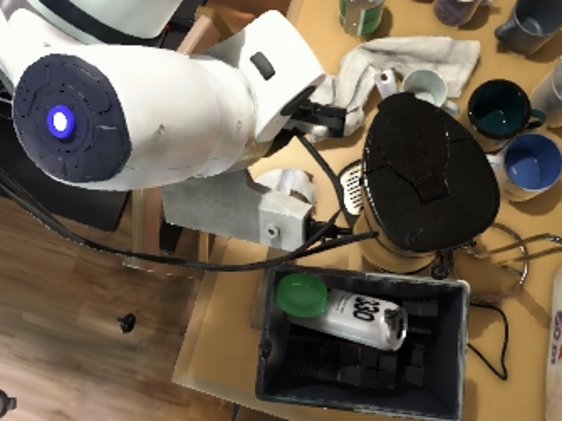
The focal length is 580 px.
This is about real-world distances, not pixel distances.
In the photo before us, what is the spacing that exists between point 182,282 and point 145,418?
1.336 feet

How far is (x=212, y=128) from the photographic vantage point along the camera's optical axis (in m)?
0.358

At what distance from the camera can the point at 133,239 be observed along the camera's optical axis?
939 mm

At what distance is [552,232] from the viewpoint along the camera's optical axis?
99.8 centimetres

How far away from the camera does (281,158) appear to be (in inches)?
41.24

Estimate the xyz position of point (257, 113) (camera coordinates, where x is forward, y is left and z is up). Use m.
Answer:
(0.410, 0.017, 0.069)

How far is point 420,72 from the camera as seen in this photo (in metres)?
0.980

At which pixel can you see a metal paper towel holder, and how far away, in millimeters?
[524, 242], 767 millimeters

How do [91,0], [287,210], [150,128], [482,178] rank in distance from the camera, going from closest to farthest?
[150,128] < [91,0] < [287,210] < [482,178]

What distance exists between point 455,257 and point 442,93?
0.928ft

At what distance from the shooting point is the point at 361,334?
2.194ft

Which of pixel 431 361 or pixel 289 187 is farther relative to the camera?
pixel 289 187

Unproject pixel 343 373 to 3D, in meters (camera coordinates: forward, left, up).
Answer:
(0.686, -0.072, -0.188)

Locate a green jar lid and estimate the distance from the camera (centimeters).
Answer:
(304,292), 68.9 centimeters

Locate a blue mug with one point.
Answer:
(519, 170)

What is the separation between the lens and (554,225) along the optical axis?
0.999 meters

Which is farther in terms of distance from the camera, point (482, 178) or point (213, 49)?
point (482, 178)

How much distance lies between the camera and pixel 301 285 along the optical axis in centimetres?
68.2

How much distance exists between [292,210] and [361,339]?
28.1cm

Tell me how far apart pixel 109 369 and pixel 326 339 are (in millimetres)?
1212
